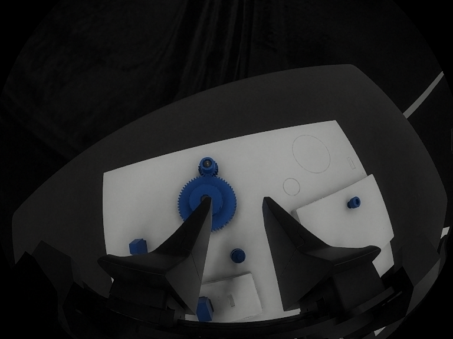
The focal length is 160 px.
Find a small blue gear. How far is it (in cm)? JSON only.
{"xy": [206, 170], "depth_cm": 17.4}
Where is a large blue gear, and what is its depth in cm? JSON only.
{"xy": [228, 198], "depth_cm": 17.0}
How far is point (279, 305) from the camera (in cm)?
12.7
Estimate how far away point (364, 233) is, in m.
0.142
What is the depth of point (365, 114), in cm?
26.0
